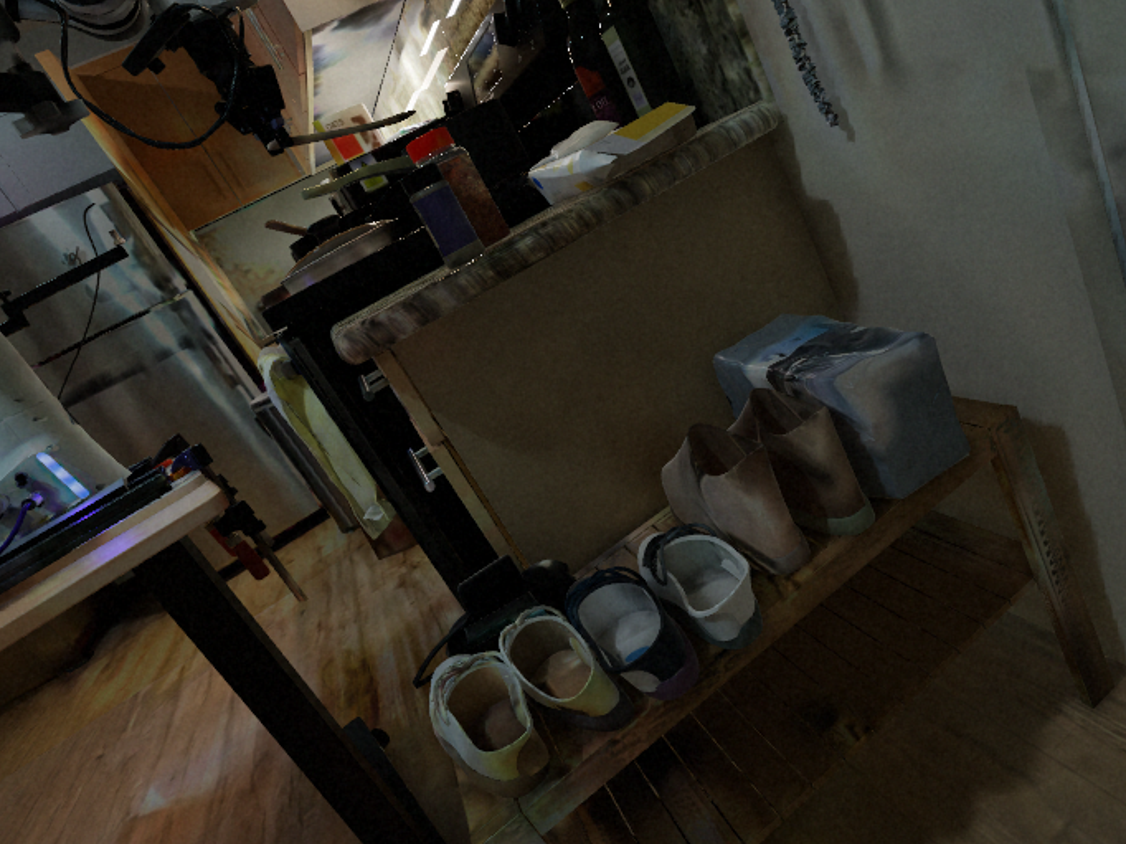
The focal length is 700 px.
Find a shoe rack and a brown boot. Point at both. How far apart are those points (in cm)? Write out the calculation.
Shoe rack: at (951, 583), depth ≈ 89.7 cm
Brown boot: at (699, 483), depth ≈ 73.2 cm
Gap across the image ≈ 37.5 cm
Depth gap = 89.7 - 73.2 = 16.5 cm
Total distance = sqrt(gap across the image^2 + depth gap^2) = sqrt(37.5^2 + 16.5^2) = 41.0 cm
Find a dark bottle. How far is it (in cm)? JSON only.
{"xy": [631, 17], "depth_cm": 94.1}
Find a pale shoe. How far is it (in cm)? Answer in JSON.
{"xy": [577, 702], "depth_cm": 59.8}
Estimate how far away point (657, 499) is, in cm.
94.8
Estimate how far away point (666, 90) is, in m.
0.973
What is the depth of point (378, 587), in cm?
231.6
